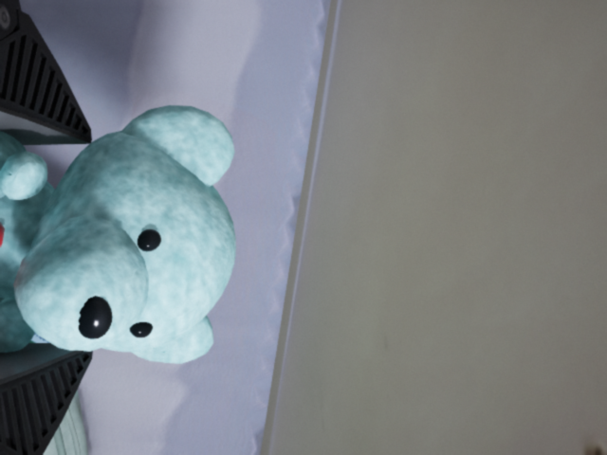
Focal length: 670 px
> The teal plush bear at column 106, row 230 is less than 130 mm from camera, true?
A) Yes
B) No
B
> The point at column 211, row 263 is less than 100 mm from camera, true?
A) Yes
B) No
B
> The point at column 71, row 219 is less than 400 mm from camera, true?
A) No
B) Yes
B
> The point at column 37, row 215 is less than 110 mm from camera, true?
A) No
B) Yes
A
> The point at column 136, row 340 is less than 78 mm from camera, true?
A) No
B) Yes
A
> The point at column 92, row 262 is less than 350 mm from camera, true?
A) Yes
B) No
A
